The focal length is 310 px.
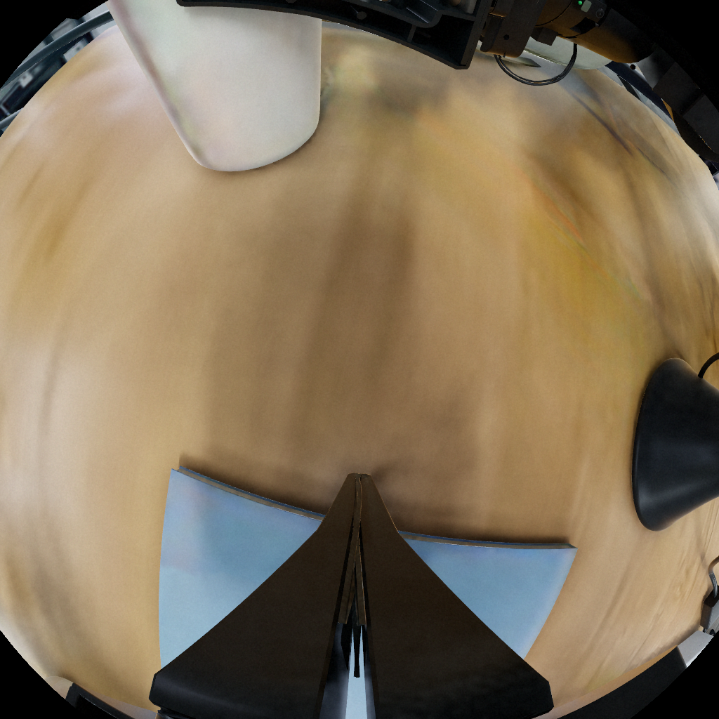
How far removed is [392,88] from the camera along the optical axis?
0.433 feet

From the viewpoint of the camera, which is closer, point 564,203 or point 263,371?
point 263,371

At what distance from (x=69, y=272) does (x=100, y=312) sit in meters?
0.04

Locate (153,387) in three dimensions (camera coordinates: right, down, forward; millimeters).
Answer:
(-79, 11, 100)

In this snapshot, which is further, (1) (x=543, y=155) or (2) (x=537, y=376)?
(1) (x=543, y=155)

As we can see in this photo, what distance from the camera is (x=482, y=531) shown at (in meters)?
0.10

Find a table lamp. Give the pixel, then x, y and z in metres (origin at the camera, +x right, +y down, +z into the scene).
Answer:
(682, 440), at (0.153, 0.038, 0.086)

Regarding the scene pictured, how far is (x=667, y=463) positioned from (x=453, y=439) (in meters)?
0.12

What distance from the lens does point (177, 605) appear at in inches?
3.14

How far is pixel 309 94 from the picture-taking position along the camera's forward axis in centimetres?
9.2

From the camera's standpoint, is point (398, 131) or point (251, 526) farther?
point (398, 131)

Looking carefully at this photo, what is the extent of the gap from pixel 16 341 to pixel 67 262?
57 mm

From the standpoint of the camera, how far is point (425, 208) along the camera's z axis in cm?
11.8

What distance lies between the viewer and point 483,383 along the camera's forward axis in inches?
4.26

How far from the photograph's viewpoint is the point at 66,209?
0.359 ft

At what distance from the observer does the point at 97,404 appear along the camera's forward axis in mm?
97

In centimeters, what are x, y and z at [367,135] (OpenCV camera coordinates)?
(0.4, -10.9, 12.3)

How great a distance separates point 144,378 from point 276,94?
0.385 ft
